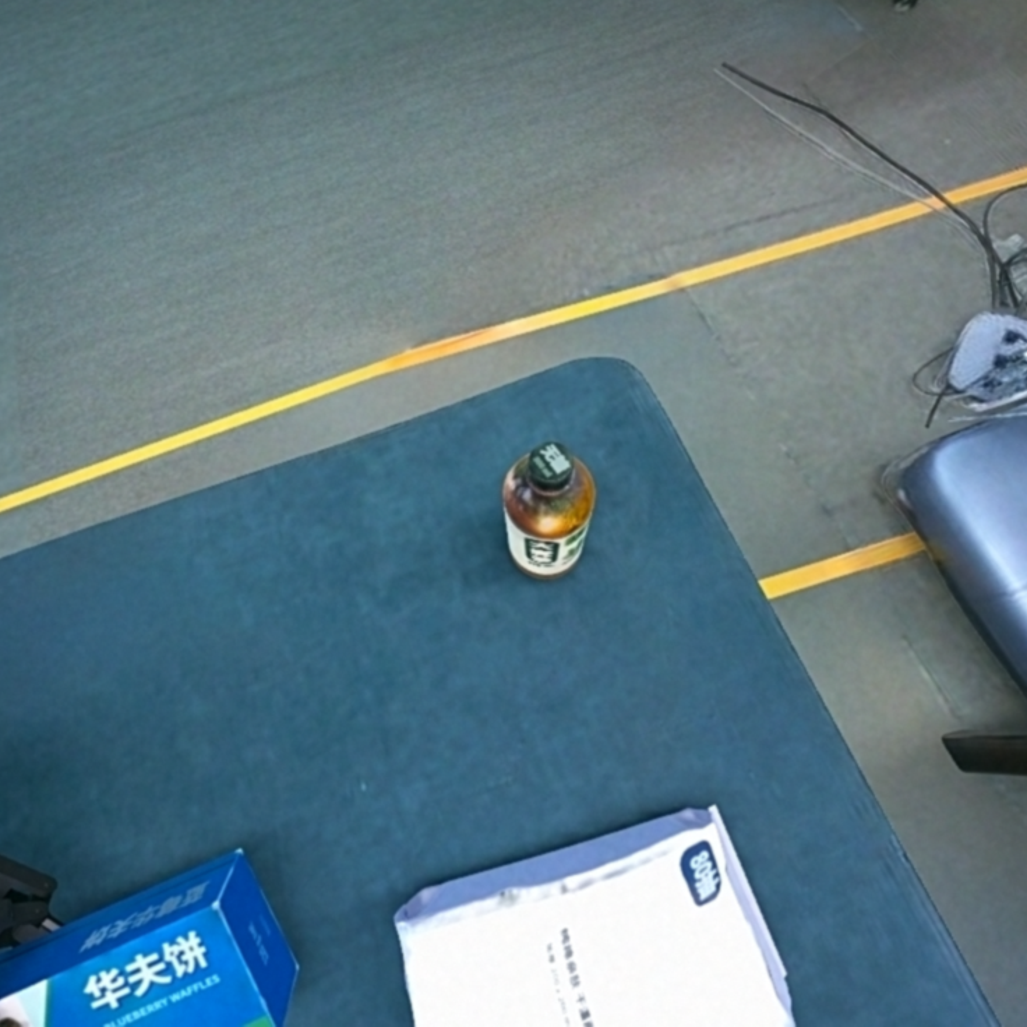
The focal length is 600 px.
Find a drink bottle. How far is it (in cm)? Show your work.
Position in the image: (529, 521)
Edge pixels: (505, 514), (589, 519)
Size in pixels = sqrt((589 - 505)^2 + (519 - 514)^2) = 84 px
Actual size ≈ 6.0 cm
Distance = focal length * actual size / size in pixels = 600 * 6.0 / 84 = 42.9 cm
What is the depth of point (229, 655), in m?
0.534
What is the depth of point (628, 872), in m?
0.359
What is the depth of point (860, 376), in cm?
143.4
